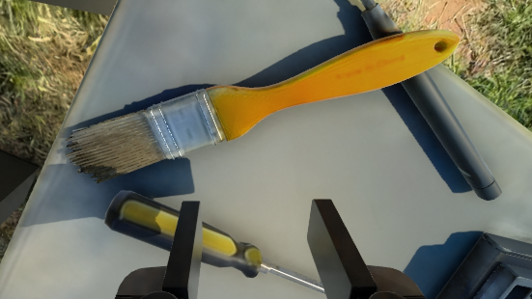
**Determine whether the grey bit case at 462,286 is positioned to the right of the gripper in the frame.
A: Yes
B: No**
A

**Quick one: lateral offset from the jaws to the paint brush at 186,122?
A: 3 cm to the left
B: 3 cm to the right**
A

**whats the distance to the point at 303,172 from the gripper fingers
A: 4 cm
B: 6 cm
C: 2 cm
D: 3 cm**
B

**How close are the fingertips to the dark grey rod near 448,123, distance-wise?
A: 17 cm
B: 7 cm
C: 11 cm
D: 5 cm**
C

**Determine how far the end effector tips are from the point at 421,172.
A: 18 cm
B: 11 cm
C: 29 cm
D: 7 cm**
B

**5.9 cm forward along the gripper axis — would that still leave it short of the grey bit case?
A: No
B: Yes**
A

